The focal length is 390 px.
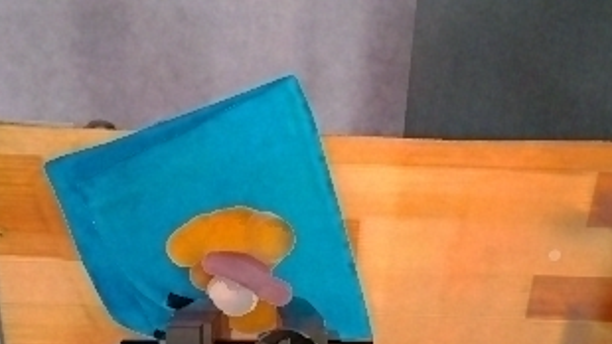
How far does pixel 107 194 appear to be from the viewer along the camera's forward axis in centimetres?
21.0

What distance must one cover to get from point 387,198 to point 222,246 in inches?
4.29

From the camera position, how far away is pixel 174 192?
0.694ft

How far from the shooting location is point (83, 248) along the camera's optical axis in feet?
0.699

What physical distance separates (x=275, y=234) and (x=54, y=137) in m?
0.153

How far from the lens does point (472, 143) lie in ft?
0.752

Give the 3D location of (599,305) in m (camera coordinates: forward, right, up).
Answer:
(0.241, 0.178, -0.084)

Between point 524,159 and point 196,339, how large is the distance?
20.0 cm

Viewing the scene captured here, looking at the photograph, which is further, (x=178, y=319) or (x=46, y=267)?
(x=46, y=267)

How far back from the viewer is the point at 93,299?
22.4cm

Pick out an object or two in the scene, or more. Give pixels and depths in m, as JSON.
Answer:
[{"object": "plush toy", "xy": [228, 248], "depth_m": 0.158}]

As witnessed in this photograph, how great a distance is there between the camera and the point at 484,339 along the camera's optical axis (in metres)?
0.239

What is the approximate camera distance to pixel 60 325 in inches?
8.81

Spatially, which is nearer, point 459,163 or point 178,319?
point 178,319

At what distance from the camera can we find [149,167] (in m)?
0.209

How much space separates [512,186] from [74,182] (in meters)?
0.245

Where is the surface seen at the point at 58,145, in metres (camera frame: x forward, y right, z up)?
(0.217, -0.140, 0.013)
